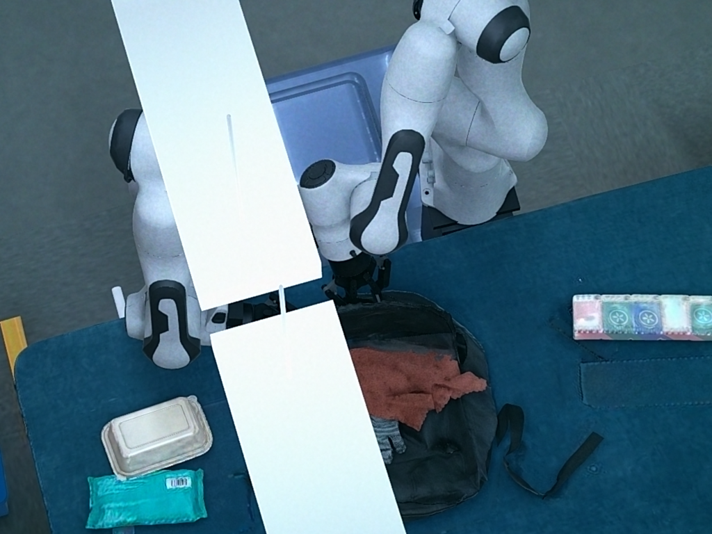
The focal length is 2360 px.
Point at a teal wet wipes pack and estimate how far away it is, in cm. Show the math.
Position in the image: (149, 506)
Endpoints: (89, 507), (203, 496)
Apparent size = √((203 - 89)² + (507 - 496)²) = 115 px
Real size ≈ 20.5 cm
Depth = focal length × real size / apparent size = 2360 × 20.5 / 115 = 420.7 cm
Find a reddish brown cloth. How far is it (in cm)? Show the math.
Position in the image: (379, 379)
Endpoints: (410, 426), (419, 354)
Apparent size = √((419 - 410)² + (426 - 354)²) = 73 px
Real size ≈ 13.2 cm
Depth = focal length × real size / apparent size = 2360 × 13.2 / 73 = 426.7 cm
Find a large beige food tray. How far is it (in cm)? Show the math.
Position in the image: (129, 436)
Endpoints: (107, 454), (207, 420)
Apparent size = √((207 - 107)² + (454 - 420)²) = 106 px
Real size ≈ 19.2 cm
Depth = focal length × real size / apparent size = 2360 × 19.2 / 106 = 427.5 cm
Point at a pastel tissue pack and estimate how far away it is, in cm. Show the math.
Position in the image: (697, 310)
Endpoints: (642, 294), (642, 340)
Apparent size = 340 - 294 = 46 px
Real size ≈ 8.4 cm
Depth = focal length × real size / apparent size = 2360 × 8.4 / 46 = 431.0 cm
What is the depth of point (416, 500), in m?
4.23
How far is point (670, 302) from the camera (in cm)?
437.8
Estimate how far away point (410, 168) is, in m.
3.94
